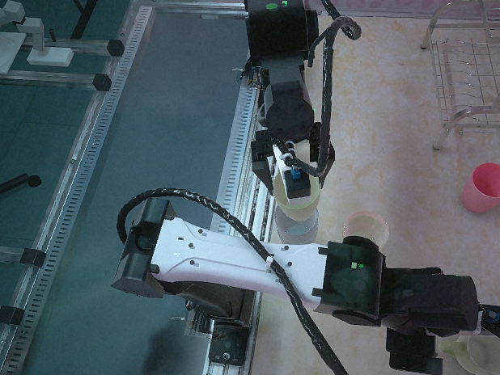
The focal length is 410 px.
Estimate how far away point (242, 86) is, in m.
1.092
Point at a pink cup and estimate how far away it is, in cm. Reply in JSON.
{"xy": [480, 197], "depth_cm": 80.7}
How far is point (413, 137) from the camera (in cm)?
97.8
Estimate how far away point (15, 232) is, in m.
1.816
